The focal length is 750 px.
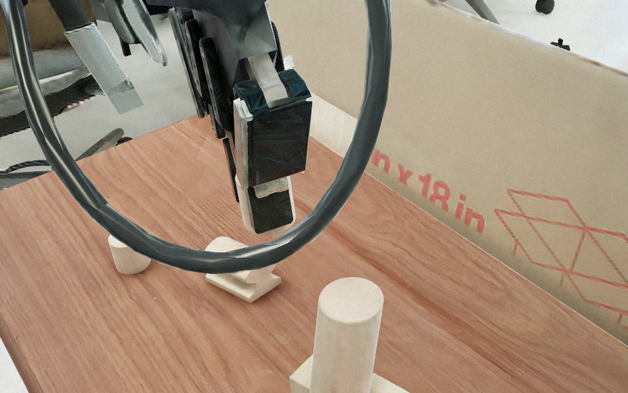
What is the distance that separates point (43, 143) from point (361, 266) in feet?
1.42

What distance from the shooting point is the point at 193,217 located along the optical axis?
2.202 ft

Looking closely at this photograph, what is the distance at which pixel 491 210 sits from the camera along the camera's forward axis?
2.031 feet

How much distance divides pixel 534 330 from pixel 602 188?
0.364ft

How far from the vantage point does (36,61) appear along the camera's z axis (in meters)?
1.44

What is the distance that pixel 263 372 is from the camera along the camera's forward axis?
20.39 inches

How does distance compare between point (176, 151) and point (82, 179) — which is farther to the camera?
point (176, 151)

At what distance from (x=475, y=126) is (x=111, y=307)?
0.33 m

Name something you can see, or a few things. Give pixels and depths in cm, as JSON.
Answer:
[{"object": "tall cylinder block", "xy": [348, 304], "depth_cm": 35.5}]

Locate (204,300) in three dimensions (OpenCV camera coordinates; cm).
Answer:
(-8.5, 8.1, 58.1)

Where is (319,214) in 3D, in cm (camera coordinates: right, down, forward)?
(0.1, 0.4, 17.6)

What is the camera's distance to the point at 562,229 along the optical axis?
565mm

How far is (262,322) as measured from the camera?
0.56m

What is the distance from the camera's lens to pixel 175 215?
26.57 inches

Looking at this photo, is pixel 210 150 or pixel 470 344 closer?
pixel 470 344

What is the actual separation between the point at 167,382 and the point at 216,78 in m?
0.27

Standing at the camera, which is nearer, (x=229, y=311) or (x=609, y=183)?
(x=609, y=183)

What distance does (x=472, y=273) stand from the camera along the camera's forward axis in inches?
22.92
